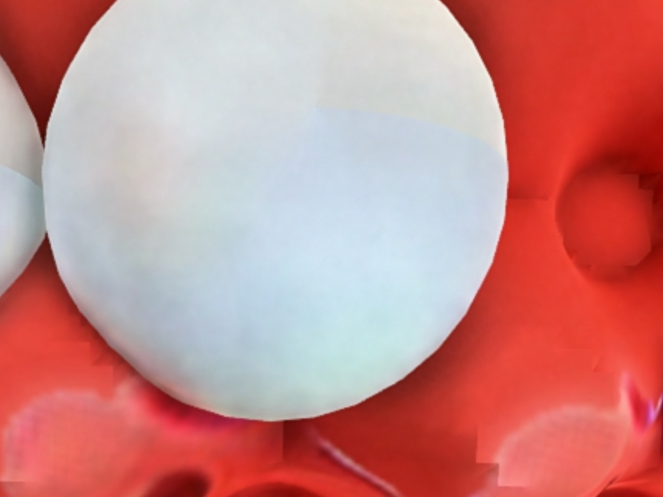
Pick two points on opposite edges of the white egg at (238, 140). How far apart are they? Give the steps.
Physical size ≈ 3.9 cm
Edges: (102, 17), (450, 333)
Size in pixels = √((450 - 102)² + (333 - 17)²) = 470 px
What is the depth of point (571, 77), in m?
0.09
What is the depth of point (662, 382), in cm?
10.6
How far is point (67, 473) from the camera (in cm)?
8.1
